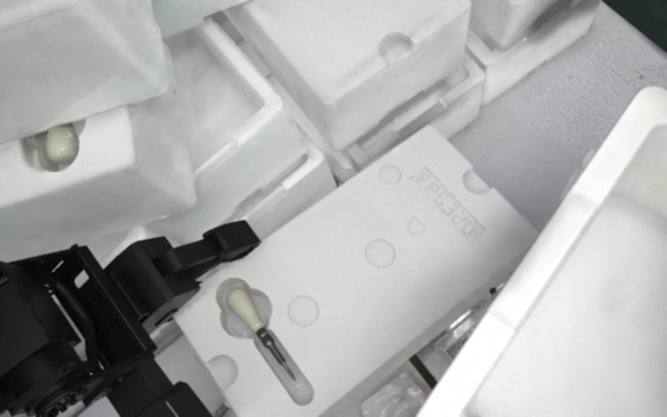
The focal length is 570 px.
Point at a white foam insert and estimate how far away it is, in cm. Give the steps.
Location: (357, 249)
Opposite edges: (218, 385), (496, 190)
Apparent size = sqrt((496 - 218)^2 + (385 - 190)^2) = 340 px
Real size: about 32.7 cm
Distance = focal length * real size / apparent size = 570 * 32.7 / 340 = 54.8 cm
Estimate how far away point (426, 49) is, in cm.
53.1
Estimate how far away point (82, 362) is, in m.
0.364
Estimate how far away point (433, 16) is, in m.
0.515
